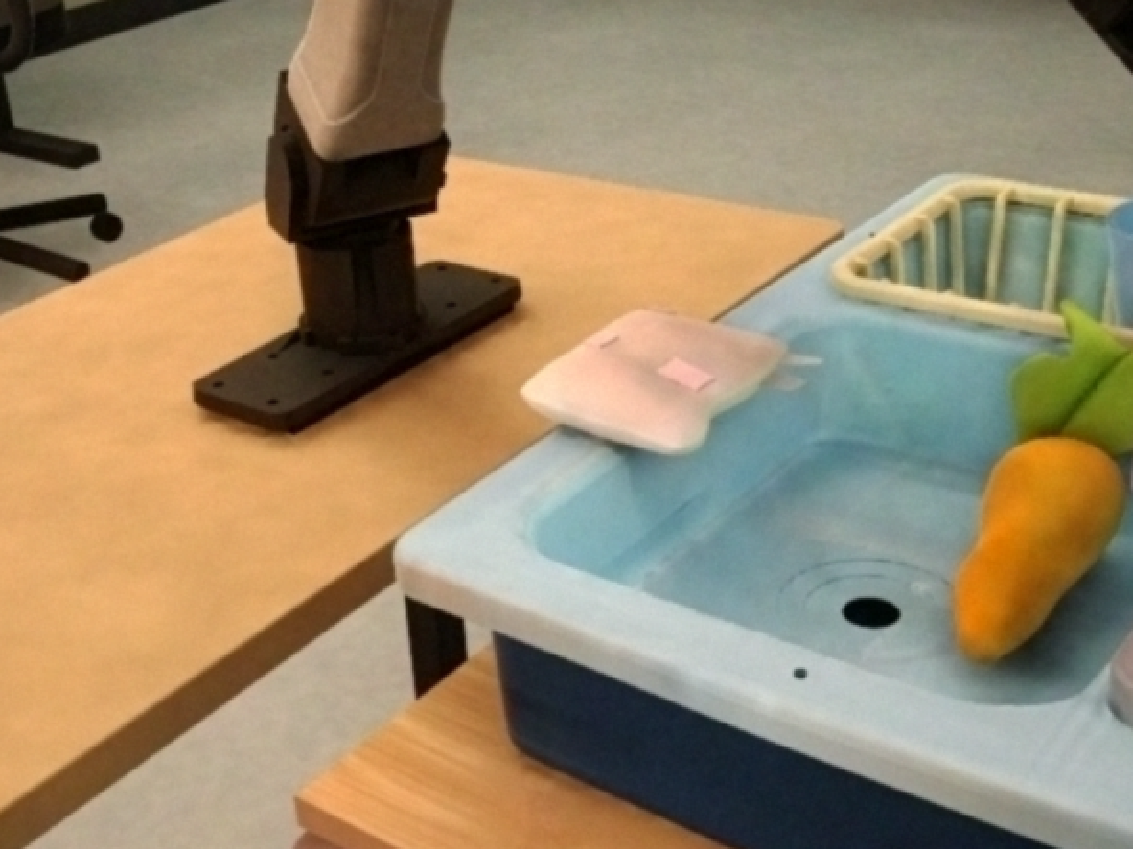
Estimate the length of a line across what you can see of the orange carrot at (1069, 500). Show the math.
Real span: about 4.3 cm
Edge pixels: (993, 469), (1121, 522)
Apparent span = sqrt((1121 - 993)^2 + (522 - 469)^2) = 139 px
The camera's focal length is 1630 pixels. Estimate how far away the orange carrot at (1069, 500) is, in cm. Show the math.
Depth = focal length * real span / apparent span = 1630 * 4.3 / 139 = 50.4 cm
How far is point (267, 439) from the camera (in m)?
0.81
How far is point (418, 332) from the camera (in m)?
0.87
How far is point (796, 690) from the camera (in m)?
0.41
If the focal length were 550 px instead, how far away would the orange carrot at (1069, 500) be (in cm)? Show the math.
Depth = focal length * real span / apparent span = 550 * 4.3 / 139 = 17.0 cm
